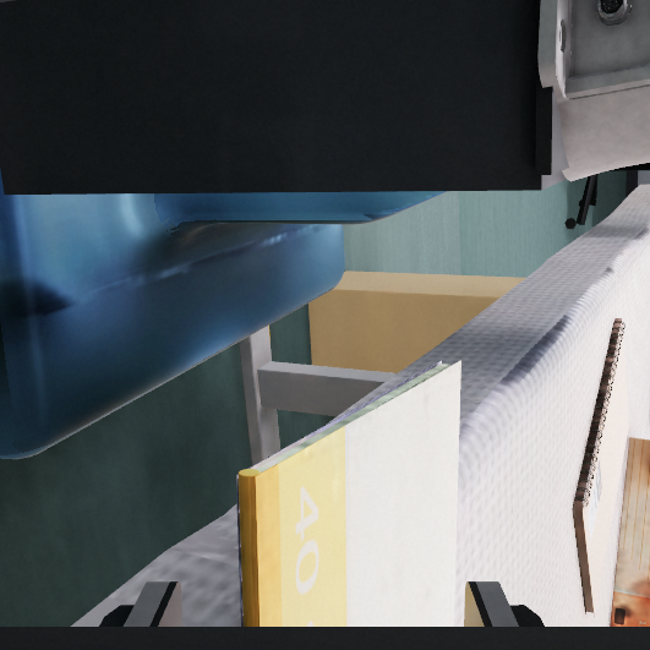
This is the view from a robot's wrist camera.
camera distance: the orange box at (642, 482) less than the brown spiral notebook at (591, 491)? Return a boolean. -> False
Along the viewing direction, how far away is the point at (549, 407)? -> 52.2 cm.
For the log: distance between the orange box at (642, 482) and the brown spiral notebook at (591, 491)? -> 27.9 cm.
